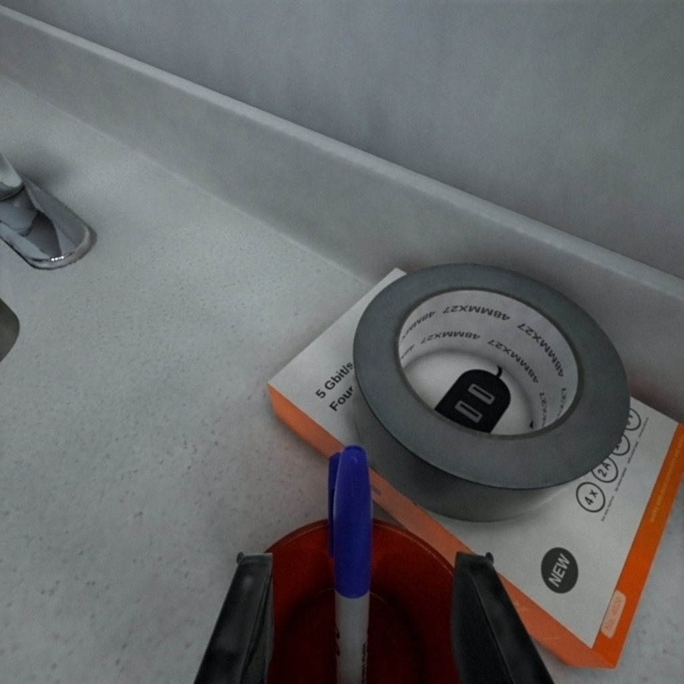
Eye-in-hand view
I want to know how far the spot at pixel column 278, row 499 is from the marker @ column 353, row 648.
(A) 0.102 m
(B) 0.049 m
(A)
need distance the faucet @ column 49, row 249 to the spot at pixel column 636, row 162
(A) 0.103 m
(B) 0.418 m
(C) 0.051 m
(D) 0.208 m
(B)
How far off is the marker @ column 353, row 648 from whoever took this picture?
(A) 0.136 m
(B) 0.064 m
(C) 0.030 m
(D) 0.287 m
(A)
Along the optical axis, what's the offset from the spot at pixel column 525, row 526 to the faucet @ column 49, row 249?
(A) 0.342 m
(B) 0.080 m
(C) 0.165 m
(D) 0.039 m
(C)
